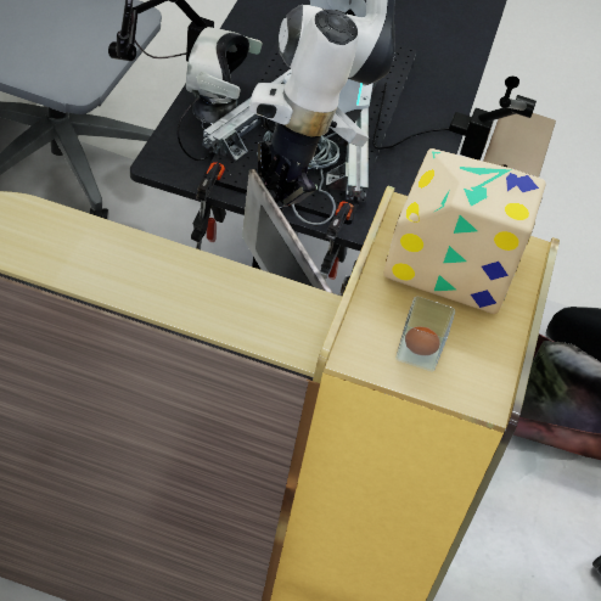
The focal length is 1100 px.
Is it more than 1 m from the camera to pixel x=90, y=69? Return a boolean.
True
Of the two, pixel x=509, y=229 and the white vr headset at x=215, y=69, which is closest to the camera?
pixel x=509, y=229
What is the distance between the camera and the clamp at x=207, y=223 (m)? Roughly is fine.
I'd say 2.2 m.
